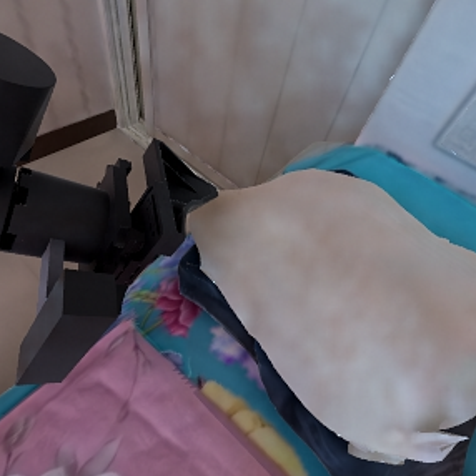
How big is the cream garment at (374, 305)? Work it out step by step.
Actual span ~ 23.7 cm
Edge pixels: (274, 179), (466, 421)
Apparent span = sqrt((466 - 274)**2 + (421 - 179)**2) = 309 px
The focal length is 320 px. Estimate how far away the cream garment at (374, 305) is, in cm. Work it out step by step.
Depth = focal length * actual span / apparent span = 320 * 23.7 / 309 = 24.5 cm
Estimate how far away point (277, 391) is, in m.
0.253
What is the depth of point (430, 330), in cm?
21.3
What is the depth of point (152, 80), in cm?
103.6
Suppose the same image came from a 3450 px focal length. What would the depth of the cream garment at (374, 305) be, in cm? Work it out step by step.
Depth = focal length * actual span / apparent span = 3450 * 23.7 / 309 = 264.6 cm
